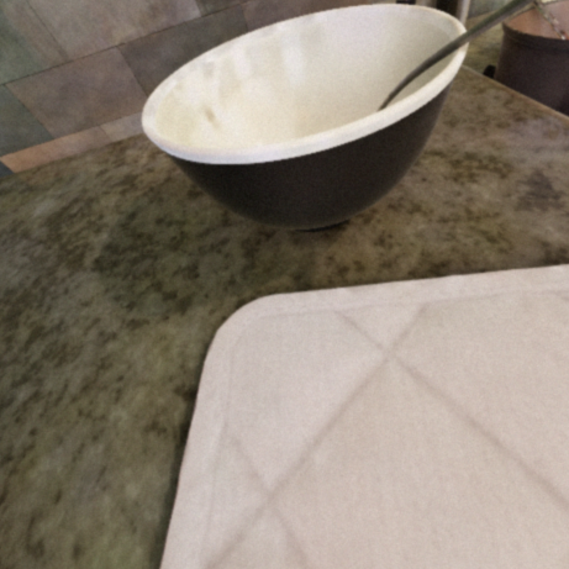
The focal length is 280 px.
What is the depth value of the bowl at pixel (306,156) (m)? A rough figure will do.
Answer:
0.06 m
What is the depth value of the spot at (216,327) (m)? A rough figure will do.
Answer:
0.12 m
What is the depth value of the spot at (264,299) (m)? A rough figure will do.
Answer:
0.11 m
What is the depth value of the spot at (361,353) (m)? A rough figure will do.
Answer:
0.09 m
